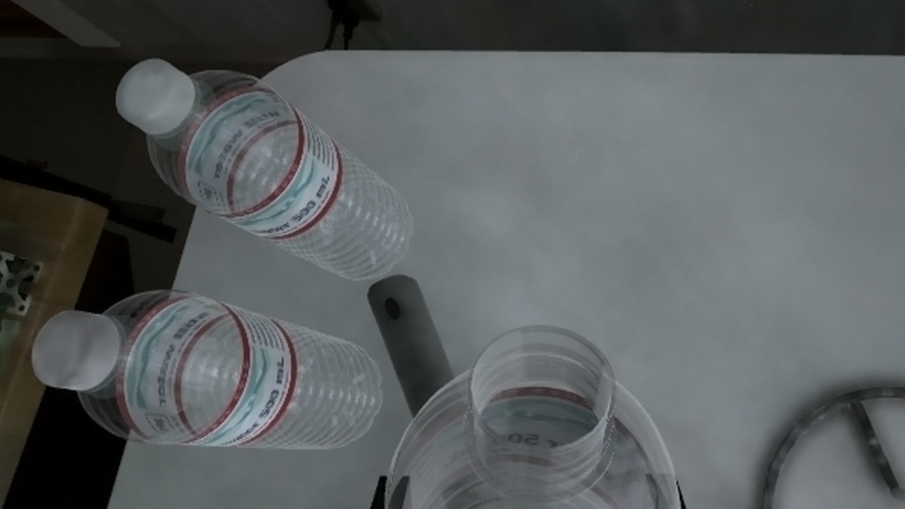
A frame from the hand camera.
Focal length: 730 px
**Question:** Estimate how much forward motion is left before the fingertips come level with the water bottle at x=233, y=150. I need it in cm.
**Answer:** Roughly 14 centimeters.

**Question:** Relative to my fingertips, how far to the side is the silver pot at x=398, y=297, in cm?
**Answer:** 6 centimeters to the left, roughly.

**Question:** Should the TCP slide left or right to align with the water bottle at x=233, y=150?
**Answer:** The water bottle at x=233, y=150? left.

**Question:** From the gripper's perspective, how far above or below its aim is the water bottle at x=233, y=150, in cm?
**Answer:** I'd say 7 centimeters up.

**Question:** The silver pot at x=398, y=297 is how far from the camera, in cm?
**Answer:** Depth: 32 centimeters.

